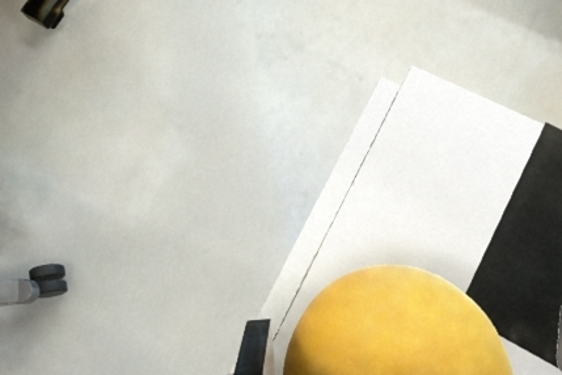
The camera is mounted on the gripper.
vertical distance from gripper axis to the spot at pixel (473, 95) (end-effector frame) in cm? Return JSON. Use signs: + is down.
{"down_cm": -6.7}

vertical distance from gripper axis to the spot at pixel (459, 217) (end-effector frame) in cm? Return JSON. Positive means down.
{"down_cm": -2.2}

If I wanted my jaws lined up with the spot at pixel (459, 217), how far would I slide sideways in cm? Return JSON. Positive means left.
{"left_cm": -2.6}

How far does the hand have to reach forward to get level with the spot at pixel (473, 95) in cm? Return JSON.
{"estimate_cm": 6.5}

